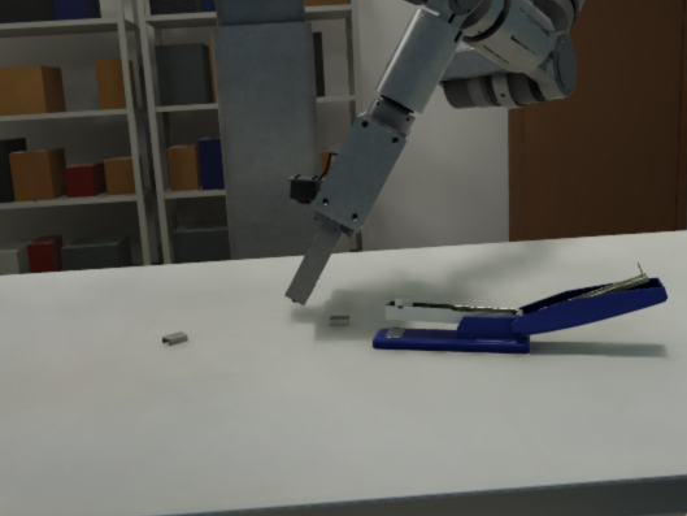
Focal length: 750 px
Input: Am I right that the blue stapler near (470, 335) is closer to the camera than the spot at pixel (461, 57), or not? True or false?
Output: True
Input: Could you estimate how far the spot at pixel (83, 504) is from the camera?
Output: 38.7 centimeters
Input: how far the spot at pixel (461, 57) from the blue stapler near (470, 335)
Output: 45.3 centimeters
